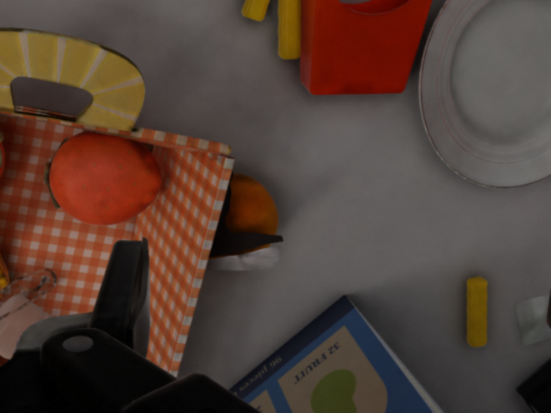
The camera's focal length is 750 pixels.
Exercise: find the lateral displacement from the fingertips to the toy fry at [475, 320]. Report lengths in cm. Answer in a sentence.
It's 15.9cm right.
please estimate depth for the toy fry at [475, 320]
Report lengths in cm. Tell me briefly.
53.5cm, roughly.
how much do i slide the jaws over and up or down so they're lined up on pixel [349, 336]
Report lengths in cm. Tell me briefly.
5.9cm right and 18.4cm down, then it's aligned.
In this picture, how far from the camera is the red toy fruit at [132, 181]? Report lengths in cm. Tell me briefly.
Close to 39.0cm.
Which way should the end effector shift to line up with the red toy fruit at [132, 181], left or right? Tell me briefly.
left
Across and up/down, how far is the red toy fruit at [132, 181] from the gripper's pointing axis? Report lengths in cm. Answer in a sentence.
The gripper should go 6.9cm left and 5.9cm down.
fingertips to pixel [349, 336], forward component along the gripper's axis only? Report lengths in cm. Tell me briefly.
26.1cm ahead.
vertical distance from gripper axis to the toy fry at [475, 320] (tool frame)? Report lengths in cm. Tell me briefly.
20.2cm down in the wrist view.
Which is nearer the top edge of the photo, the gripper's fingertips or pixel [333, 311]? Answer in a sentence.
The gripper's fingertips are nearer the top of the photo than pixel [333, 311].
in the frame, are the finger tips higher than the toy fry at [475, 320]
Yes.
